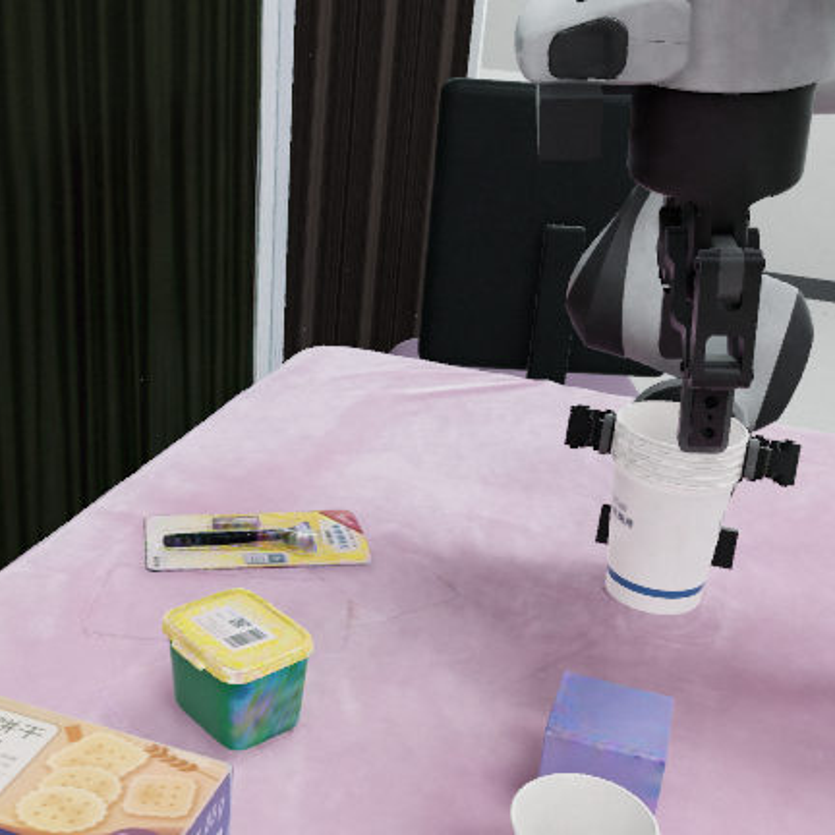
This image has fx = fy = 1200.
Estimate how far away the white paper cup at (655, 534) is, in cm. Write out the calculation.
Physical size ≈ 5.8 cm
Edge pixels: (609, 526), (714, 546)
Size in pixels = √((714 − 609)² + (546 − 526)²) = 107 px
Depth = focal length × physical size / size in pixels = 1200 × 5.8 / 107 = 65.0 cm
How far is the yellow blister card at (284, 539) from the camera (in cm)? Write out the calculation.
Physical size ≈ 18.7 cm
Edge pixels: (145, 544), (365, 537)
Size in pixels = √((365 − 145)² + (544 − 537)²) = 220 px
Depth = focal length × physical size / size in pixels = 1200 × 18.7 / 220 = 102.0 cm
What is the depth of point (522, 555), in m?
1.032
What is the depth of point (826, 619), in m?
0.965
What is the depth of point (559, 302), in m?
1.814
